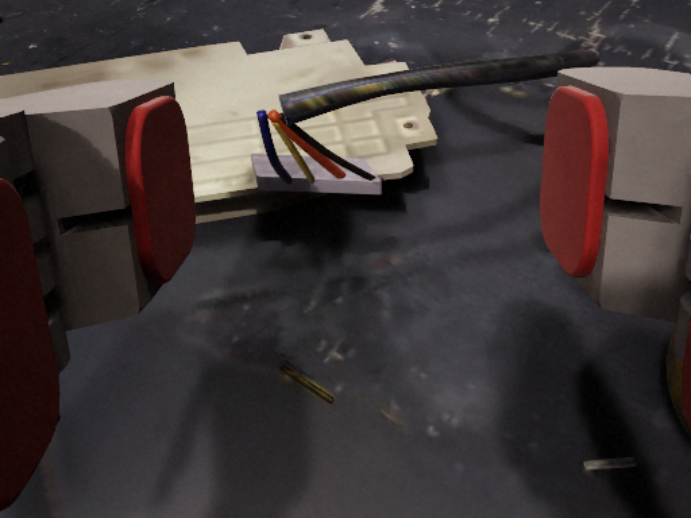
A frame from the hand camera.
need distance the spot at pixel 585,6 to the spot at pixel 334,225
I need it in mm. About 179 mm
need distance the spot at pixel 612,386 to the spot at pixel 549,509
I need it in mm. About 38 mm
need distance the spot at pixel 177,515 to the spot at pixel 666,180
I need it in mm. About 121 mm
